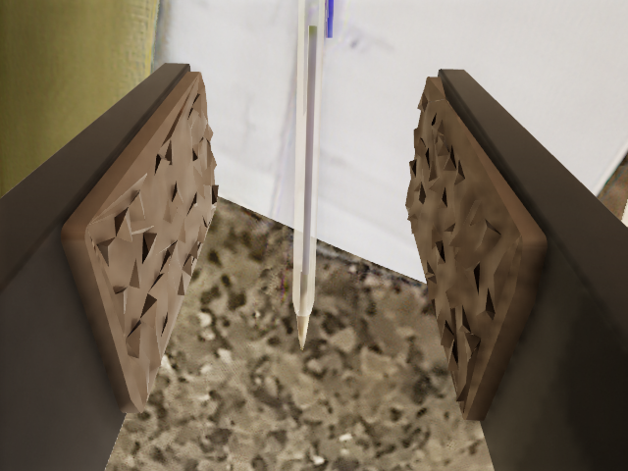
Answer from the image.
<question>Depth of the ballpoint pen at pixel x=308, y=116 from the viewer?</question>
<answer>0.153 meters</answer>
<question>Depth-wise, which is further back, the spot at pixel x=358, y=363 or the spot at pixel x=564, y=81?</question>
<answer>The spot at pixel x=358, y=363</answer>
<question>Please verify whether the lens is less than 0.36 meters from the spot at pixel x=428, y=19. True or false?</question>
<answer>True</answer>
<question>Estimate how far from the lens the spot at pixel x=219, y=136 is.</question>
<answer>0.162 meters</answer>
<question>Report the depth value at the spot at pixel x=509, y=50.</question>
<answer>0.154 meters</answer>
